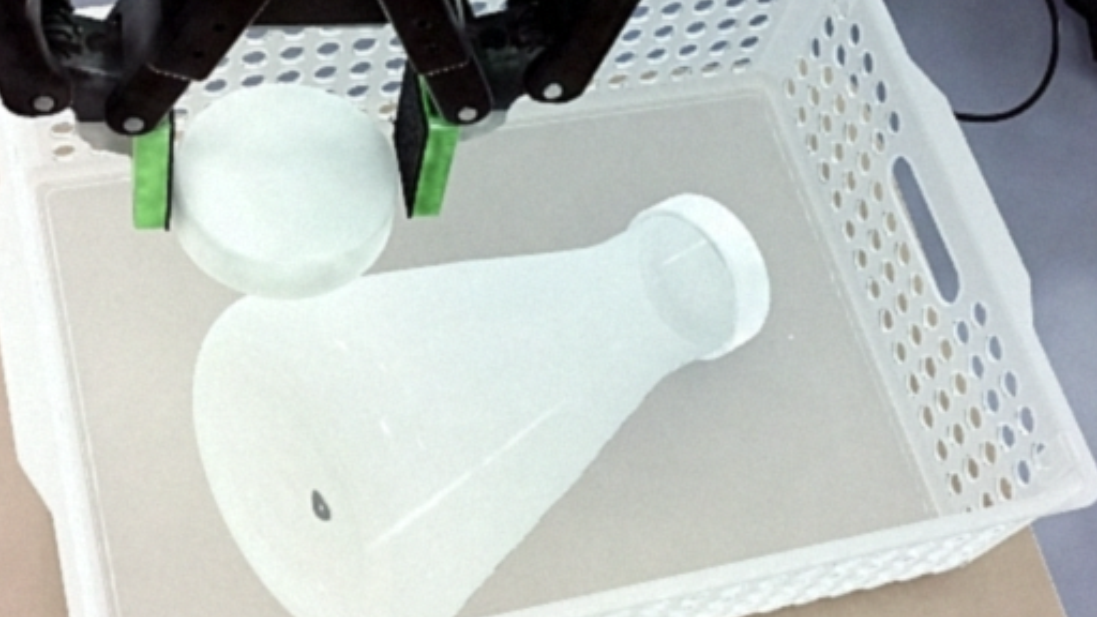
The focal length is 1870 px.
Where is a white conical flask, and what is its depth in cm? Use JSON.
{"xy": [395, 500], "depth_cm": 46.8}
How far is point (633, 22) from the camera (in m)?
0.635
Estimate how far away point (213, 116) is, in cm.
43.4
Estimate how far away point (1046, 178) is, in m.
1.853
